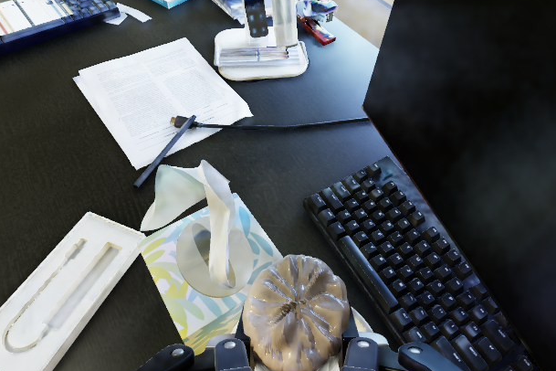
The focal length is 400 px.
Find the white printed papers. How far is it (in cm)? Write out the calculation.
Location: (125, 96)
Edges: (104, 122), (213, 70)
Span in pixels = sqrt((213 - 104)**2 + (122 - 70)**2) = 121 px
Real span ~ 22.3 cm
Depth = focal length * real span / span in pixels = 400 * 22.3 / 121 = 73.7 cm
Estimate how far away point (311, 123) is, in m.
0.698
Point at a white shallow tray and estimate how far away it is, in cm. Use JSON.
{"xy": [81, 287], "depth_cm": 49.1}
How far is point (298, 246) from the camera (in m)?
0.547
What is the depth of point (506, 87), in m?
0.346
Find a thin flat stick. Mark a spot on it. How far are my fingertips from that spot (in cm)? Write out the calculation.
Where the fingertips would meet: at (297, 320), depth ~ 20.5 cm
Thin flat stick: at (149, 168), depth ~ 60.8 cm
Forward = object depth - fingertip depth = 60.8 - 20.5 = 40.3 cm
Right of the fingertips ~ -22.3 cm
Down from the fingertips ~ -7.0 cm
Distance = sqrt(forward**2 + right**2 + down**2) = sqrt(40.3**2 + (-22.3)**2 + (-7.0)**2) = 46.6 cm
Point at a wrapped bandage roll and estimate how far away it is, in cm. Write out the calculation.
Location: (278, 304)
Edges: (242, 325), (347, 325)
Span in pixels = 347 - 242 = 105 px
Real span ~ 4.5 cm
Depth = focal length * real span / span in pixels = 400 * 4.5 / 105 = 17.1 cm
